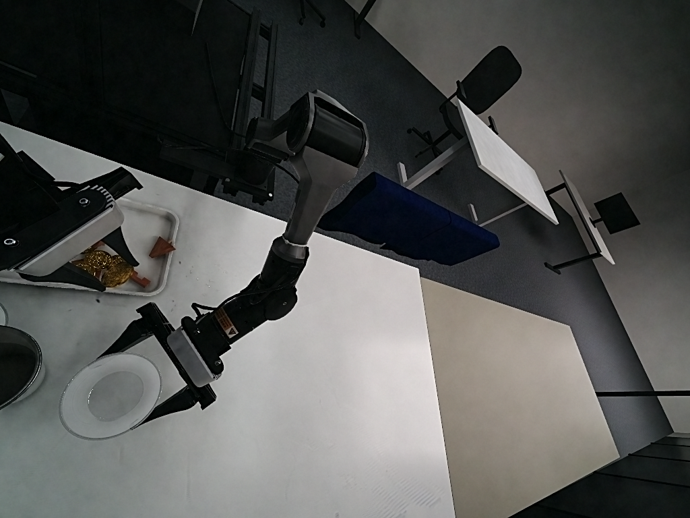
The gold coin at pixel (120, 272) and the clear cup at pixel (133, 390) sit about 21.9 cm from each other.
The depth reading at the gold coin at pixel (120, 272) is 31.3 cm.
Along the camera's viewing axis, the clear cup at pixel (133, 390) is 41.3 cm out.
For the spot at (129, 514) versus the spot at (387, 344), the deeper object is the spot at (387, 344).
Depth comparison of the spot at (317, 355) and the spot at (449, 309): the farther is the spot at (449, 309).
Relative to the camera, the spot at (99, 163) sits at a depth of 50.4 cm.
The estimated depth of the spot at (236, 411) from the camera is 48.7 cm.
